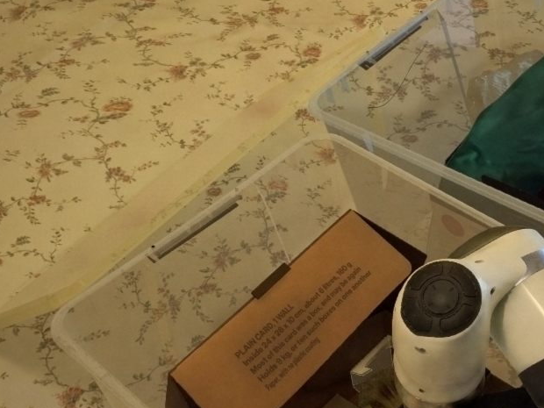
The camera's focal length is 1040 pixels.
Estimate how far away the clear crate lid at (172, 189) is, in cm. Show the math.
Physical size ~ 59.9 cm
Endpoints: (1, 328), (378, 25)
Size in the image = sqrt((378 - 1)**2 + (328 - 25)**2) = 484 px
Depth = focal length * physical size / size in the image = 1040 * 59.9 / 484 = 128.7 cm
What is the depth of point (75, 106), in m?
1.684
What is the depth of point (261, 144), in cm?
161.4
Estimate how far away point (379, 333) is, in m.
1.233
